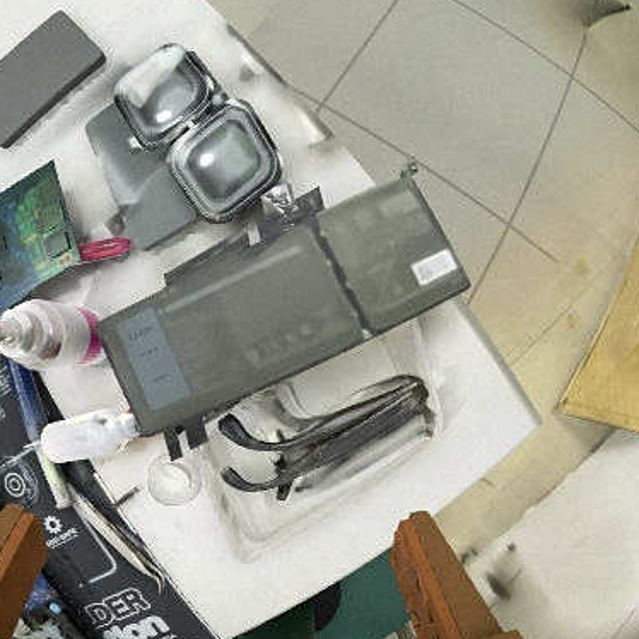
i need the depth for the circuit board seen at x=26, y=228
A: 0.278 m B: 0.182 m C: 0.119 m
A: 0.278 m
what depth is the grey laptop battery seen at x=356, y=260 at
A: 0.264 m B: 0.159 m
A: 0.264 m
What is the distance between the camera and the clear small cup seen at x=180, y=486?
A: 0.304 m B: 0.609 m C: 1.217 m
A: 0.304 m
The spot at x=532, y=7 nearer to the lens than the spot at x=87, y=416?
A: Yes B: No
B: No
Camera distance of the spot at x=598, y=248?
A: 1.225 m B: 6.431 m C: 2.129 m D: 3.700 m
A: 1.225 m
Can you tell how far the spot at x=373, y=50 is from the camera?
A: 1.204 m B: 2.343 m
A: 1.204 m
